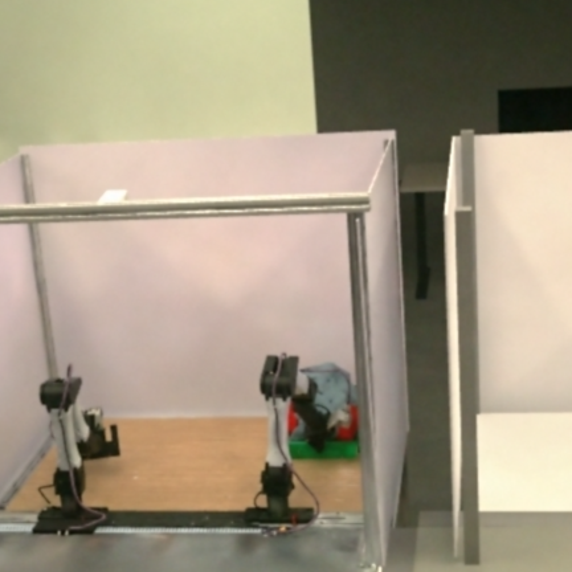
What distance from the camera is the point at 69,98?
4.170 metres

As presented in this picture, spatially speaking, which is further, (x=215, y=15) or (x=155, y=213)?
(x=215, y=15)

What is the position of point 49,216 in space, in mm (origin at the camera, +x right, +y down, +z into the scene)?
(-586, -172, 3149)

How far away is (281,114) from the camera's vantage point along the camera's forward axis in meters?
4.084

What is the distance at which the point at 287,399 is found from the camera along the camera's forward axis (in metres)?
3.554

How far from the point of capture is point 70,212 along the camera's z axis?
3139mm

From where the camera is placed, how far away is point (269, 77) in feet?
13.302

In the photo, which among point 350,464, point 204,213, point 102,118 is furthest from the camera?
point 102,118

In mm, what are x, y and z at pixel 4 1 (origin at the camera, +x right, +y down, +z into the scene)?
(-904, -912, 4106)

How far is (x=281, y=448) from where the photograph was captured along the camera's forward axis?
353.0 cm

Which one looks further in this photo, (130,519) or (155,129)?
(155,129)

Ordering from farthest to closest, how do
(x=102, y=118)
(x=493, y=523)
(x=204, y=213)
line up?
1. (x=102, y=118)
2. (x=493, y=523)
3. (x=204, y=213)

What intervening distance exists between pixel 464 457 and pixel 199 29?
1.679 metres

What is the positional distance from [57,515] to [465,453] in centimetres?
124.9

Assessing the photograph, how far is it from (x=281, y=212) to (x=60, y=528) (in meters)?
1.210

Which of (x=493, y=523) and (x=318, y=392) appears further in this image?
(x=318, y=392)

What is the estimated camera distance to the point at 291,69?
4037 mm

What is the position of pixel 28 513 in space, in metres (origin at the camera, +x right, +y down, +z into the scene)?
(-0.768, 0.677, 3.752)

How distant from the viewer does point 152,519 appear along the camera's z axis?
3.636m

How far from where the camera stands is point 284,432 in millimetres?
3549

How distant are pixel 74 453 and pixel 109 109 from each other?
1182mm

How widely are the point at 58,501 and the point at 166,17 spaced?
154.9 centimetres

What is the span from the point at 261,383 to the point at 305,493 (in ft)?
1.351
